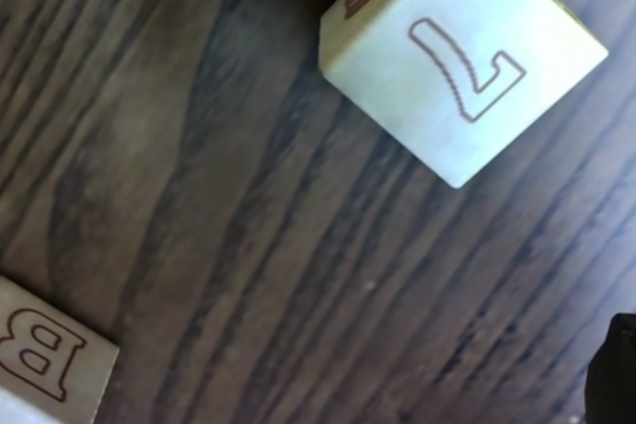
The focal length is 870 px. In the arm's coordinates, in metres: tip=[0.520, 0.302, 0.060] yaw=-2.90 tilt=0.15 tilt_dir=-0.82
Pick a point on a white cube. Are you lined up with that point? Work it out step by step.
White cube: pixel (437, 82)
Going straight down, the gripper lands at: (293, 101)
Error right in the image ≈ 0.023 m
Error up in the image ≈ 0.016 m
Image right, in the arm's axes = (cos(yaw), sin(yaw)) = (cos(-2.90), sin(-2.90)) = (-0.971, -0.239)
Image up, in the arm's axes = (-sin(yaw), cos(yaw)) = (0.239, -0.971)
Move = error right * image right + error up * image up = 0.023 * (-0.971, -0.239) + 0.016 * (0.239, -0.971) = (-0.019, -0.021) m
Target = tip + move = (0.520, 0.302) + (-0.019, -0.021) = (0.501, 0.281) m
Distance to move = sqrt((-0.019)^2 + (-0.021)^2) = 0.028 m
Lined up (within 0.02 m)? 0.028 >= 0.02, so no
